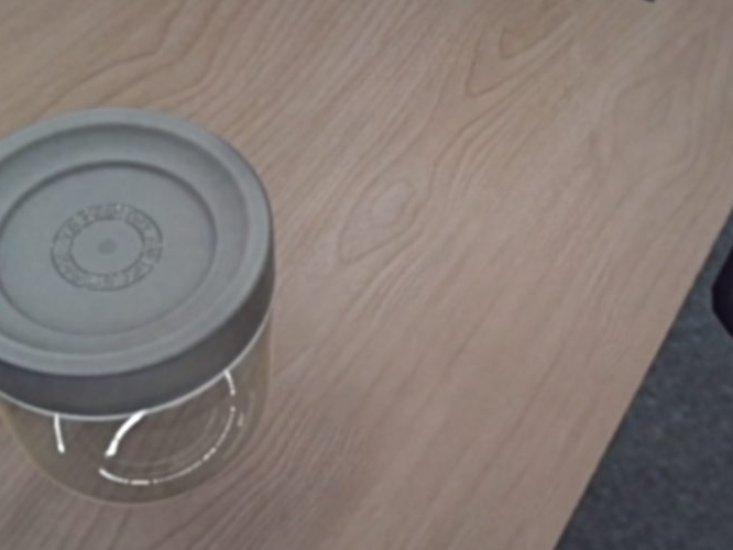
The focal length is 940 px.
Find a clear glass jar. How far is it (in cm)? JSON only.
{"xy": [174, 458], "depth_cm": 23.9}
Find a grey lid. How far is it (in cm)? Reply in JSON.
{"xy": [77, 309], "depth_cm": 21.4}
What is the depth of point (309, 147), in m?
0.354
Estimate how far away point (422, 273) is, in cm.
32.4
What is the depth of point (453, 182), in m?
0.349
